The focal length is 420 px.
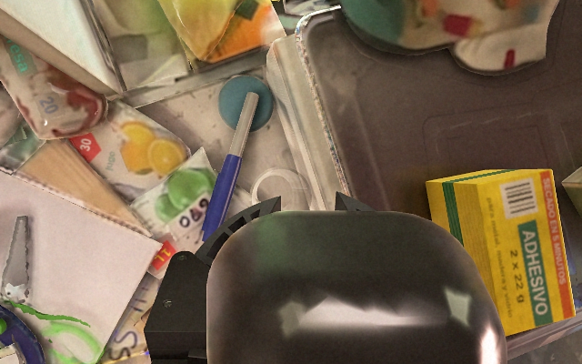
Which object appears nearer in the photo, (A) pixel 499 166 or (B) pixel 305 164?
(A) pixel 499 166

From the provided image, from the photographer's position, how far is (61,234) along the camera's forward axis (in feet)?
1.027

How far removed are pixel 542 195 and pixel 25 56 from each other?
1.091 ft

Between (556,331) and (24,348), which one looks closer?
(24,348)

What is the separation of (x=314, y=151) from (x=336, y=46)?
69 mm

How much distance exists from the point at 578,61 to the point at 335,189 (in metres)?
0.178

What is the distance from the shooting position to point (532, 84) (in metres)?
0.267

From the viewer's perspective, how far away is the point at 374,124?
25.4 centimetres

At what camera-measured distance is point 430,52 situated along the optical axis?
258 millimetres

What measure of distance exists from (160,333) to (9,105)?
27.5cm

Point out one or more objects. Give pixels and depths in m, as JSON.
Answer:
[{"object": "craft scissors", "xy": [19, 274], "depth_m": 0.318}, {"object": "white paper sheet", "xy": [91, 289], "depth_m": 0.326}, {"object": "marker", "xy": [248, 112], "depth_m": 0.342}, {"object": "fruit drink packet", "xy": [129, 140], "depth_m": 0.316}]

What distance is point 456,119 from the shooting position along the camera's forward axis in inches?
10.28

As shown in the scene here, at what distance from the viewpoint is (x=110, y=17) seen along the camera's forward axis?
0.318 metres

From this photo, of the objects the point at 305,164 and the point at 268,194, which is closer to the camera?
the point at 305,164

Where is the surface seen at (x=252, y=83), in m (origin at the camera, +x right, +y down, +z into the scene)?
(-0.033, -0.084, 0.354)

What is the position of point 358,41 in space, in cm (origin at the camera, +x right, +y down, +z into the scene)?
(4.1, -8.5, 25.2)

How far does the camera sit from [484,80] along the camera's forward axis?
26.3 centimetres

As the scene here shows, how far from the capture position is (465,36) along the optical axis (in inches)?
9.76
